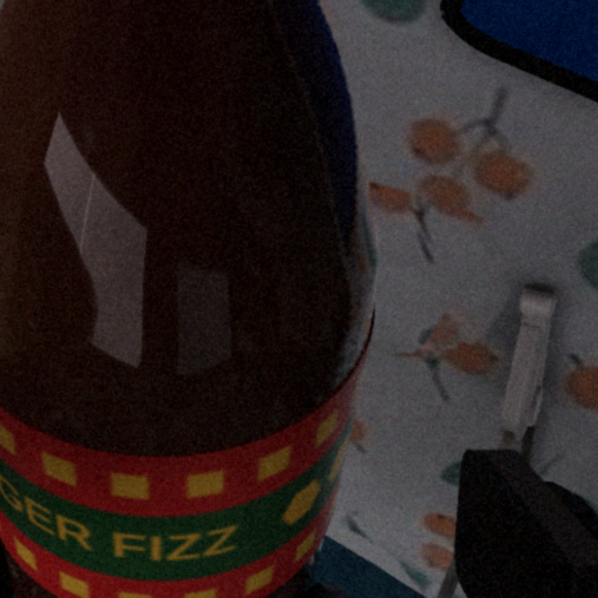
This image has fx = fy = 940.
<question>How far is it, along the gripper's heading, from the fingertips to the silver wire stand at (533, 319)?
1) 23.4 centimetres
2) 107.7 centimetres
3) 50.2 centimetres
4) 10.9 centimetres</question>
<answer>1) 23.4 centimetres</answer>
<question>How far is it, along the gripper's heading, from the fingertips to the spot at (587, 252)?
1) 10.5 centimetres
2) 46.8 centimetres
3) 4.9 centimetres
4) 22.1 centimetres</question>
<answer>4) 22.1 centimetres</answer>
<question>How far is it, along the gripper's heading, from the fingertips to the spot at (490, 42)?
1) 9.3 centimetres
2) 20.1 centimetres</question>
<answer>2) 20.1 centimetres</answer>
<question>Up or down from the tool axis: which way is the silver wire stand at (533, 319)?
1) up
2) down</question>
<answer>2) down</answer>
